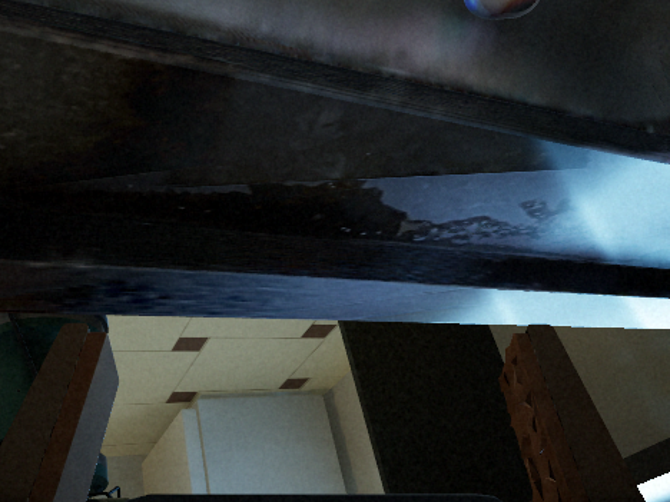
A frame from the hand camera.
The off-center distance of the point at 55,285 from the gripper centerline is 9.4 cm to the left.
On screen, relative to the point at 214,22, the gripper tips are lower.
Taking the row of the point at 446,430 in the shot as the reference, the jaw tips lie above it.
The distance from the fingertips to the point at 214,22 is 15.4 cm.
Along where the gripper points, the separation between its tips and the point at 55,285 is 11.7 cm.
